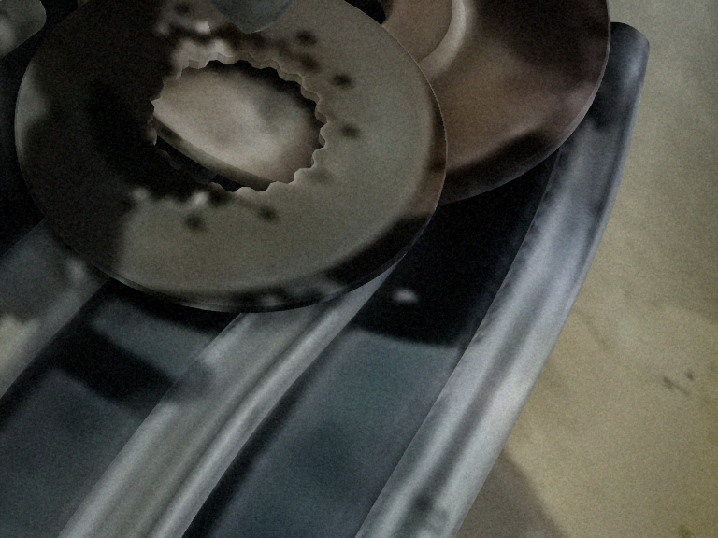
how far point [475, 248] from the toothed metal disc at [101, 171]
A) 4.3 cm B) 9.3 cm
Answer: B
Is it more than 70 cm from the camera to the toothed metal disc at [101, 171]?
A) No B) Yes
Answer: A
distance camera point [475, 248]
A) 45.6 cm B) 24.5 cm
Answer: A
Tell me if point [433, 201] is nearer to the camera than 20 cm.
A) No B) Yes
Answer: A
